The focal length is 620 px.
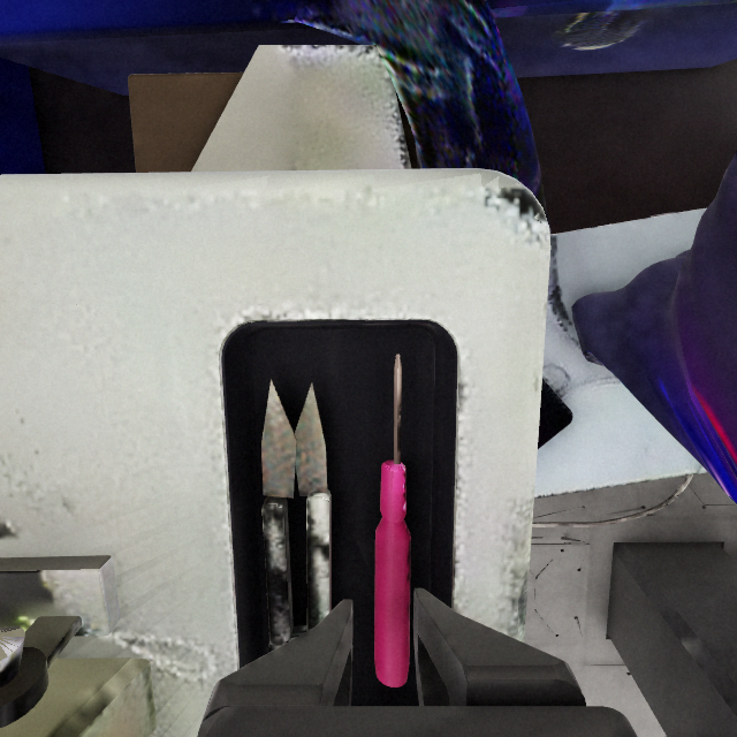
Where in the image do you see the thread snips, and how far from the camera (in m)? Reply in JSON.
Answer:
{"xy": [283, 442], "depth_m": 0.190}

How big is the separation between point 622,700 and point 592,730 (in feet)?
2.494

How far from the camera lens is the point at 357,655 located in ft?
0.705

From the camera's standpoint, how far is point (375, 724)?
0.098 meters

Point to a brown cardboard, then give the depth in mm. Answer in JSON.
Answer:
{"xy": [171, 118], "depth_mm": 407}

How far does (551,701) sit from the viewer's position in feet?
0.340

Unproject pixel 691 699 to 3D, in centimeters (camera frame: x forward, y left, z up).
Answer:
(51.8, -27.1, -27.8)

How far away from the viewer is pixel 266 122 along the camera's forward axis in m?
0.401

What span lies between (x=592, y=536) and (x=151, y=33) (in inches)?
24.84

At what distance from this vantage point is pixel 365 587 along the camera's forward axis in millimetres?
209

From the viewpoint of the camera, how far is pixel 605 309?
38.7 cm

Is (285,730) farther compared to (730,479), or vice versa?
(730,479)

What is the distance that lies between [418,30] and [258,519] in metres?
0.326

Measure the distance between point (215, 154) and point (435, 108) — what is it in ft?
0.478

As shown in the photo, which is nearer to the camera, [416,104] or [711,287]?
[711,287]

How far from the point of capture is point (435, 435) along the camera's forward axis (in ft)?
0.640

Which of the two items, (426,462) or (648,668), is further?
(648,668)

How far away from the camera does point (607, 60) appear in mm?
719

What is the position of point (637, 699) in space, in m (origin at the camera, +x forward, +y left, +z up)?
(0.725, -0.316, -0.389)
